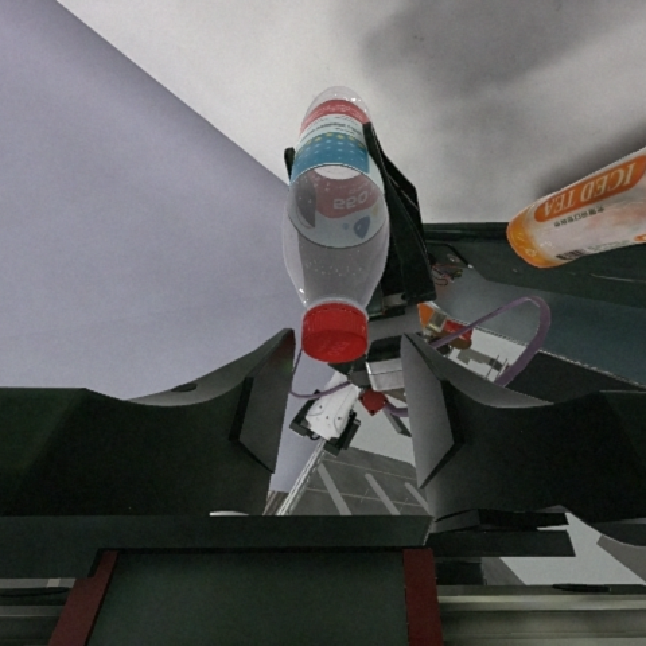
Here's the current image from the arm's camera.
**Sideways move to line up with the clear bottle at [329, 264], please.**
My estimate is 0.9 cm to the left.

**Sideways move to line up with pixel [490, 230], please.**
My estimate is 19.6 cm to the right.

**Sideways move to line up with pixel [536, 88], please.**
My estimate is 13.0 cm to the right.

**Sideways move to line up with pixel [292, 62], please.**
My estimate is 6.3 cm to the left.

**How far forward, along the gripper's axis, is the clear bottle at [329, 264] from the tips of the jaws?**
Approx. 2.5 cm.

